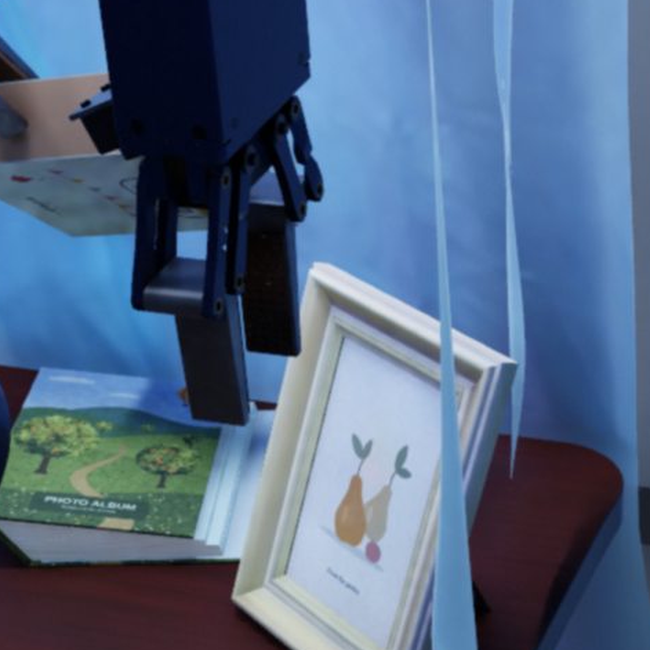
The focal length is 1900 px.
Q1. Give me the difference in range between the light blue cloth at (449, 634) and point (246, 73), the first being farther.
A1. 240 mm

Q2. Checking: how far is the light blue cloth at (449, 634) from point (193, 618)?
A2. 241 mm

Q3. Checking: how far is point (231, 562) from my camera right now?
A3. 1129 mm

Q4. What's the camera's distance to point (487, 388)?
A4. 929 mm

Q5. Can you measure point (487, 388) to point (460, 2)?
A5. 283 mm

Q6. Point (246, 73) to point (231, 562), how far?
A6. 536 mm

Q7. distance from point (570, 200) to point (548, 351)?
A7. 105 mm

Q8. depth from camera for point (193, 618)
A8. 1085 mm

